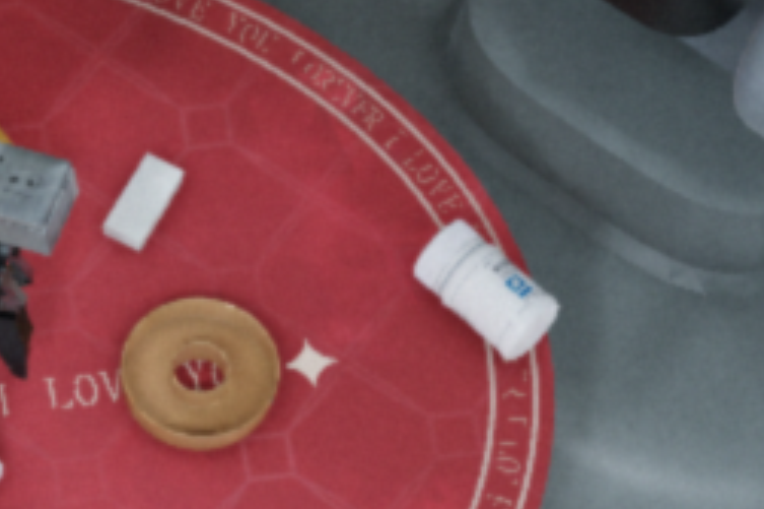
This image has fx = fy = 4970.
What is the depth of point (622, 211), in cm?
282.9
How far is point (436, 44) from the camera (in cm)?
289.5
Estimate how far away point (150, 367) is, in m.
2.628
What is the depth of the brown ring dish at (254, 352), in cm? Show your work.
Actual size ≈ 8.5 cm
Edge pixels: (118, 374), (280, 374)
Apparent size = 280 − 118 = 162 px
Distance = focal length × actual size / apparent size = 4970 × 8.5 / 162 = 260.8 cm
